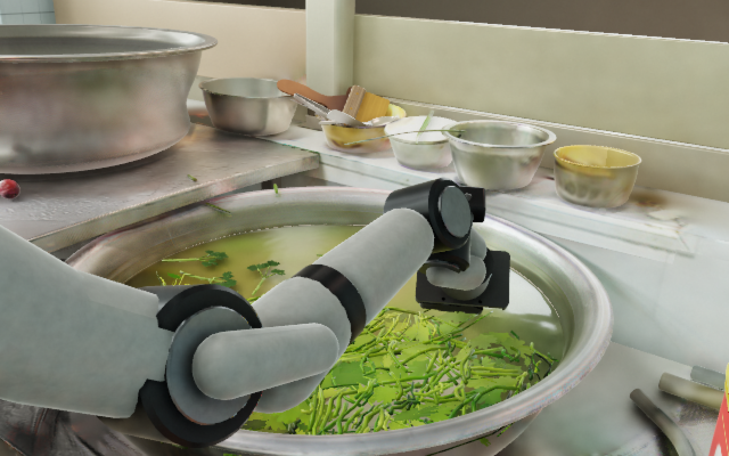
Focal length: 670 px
1. How far does the coriander handful at 377,391 lie from the point of view of this shot? No need to be exact.
67 centimeters.
2. How far does the large grey steel bowl at 112,81 lie from the point of view of this shot? No need to be exact.
94 centimeters.
3. How far does the small round metal container at 599,170 lie from the point of view of this shot? No need to be exact.
96 centimeters.
